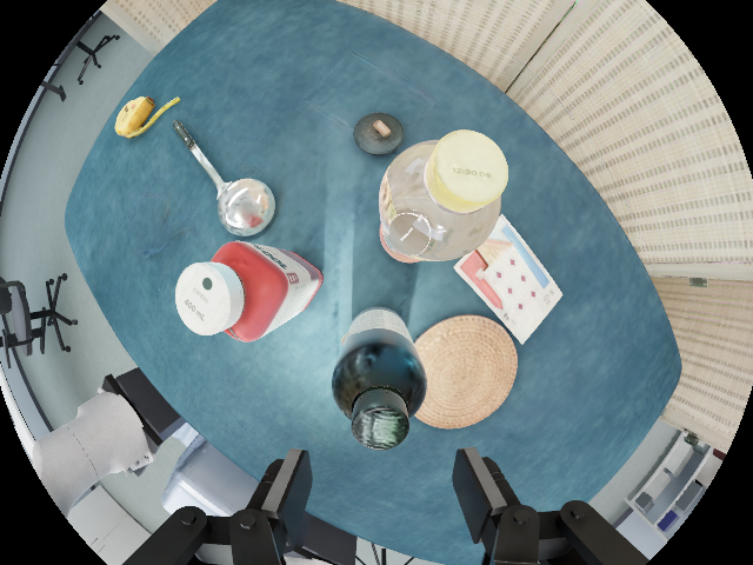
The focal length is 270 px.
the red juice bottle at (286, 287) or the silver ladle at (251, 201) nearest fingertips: the red juice bottle
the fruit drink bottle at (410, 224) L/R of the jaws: right
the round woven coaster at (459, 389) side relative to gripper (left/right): right
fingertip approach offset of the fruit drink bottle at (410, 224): 3.7 cm
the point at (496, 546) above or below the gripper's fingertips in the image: below
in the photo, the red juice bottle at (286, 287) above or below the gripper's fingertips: above
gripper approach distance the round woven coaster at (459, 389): 21.2 cm
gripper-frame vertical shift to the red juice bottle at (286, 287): up 6.9 cm
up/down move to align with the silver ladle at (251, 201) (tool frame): up 15.6 cm
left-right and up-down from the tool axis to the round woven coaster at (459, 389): right 10.1 cm and down 6.9 cm
